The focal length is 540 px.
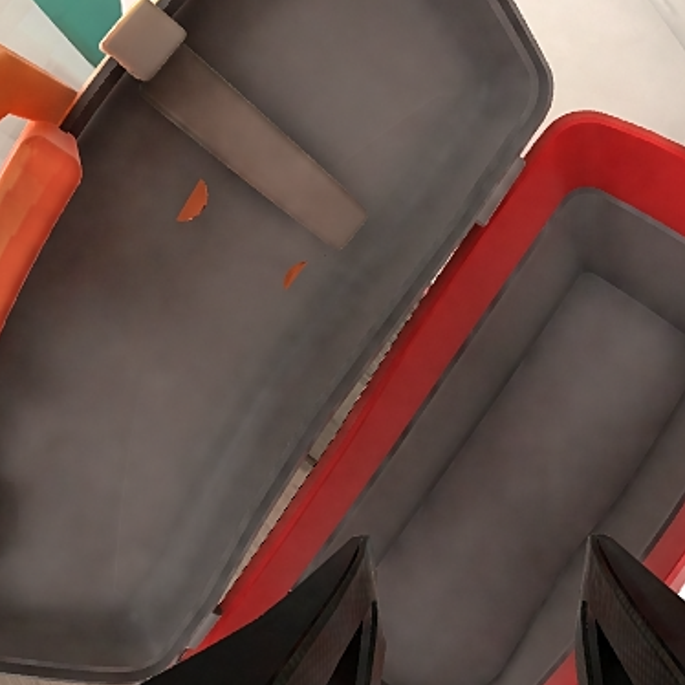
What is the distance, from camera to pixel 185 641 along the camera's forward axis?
0.171 m

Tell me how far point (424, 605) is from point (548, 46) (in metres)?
0.564

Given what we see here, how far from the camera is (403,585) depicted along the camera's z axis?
24.4 cm

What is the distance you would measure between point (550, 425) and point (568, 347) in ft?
0.126

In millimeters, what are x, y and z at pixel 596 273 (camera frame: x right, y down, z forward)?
(120, -33, 234)

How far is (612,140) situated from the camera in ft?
0.488

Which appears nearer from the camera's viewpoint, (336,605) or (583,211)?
(336,605)

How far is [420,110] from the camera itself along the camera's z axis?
0.516 ft

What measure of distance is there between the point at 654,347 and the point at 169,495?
213 mm

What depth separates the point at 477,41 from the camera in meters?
0.149

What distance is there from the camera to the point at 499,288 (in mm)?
189

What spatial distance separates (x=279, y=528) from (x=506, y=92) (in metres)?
0.161

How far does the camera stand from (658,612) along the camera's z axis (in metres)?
0.053

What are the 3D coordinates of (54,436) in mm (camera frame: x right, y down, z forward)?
(-85, 27, 140)

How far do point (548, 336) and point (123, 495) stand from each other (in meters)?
0.193

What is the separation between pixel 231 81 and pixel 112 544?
149 mm

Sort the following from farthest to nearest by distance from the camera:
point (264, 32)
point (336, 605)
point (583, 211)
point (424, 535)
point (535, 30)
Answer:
point (535, 30)
point (424, 535)
point (583, 211)
point (264, 32)
point (336, 605)

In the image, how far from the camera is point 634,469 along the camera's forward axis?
0.688 feet

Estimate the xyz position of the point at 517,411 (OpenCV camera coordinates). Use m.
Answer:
(0.081, 0.032, 0.239)

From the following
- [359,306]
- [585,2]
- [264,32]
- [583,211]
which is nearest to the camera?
[264,32]

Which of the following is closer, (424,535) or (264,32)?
(264,32)

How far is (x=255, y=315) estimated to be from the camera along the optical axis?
0.527 ft

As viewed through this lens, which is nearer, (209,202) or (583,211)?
(209,202)
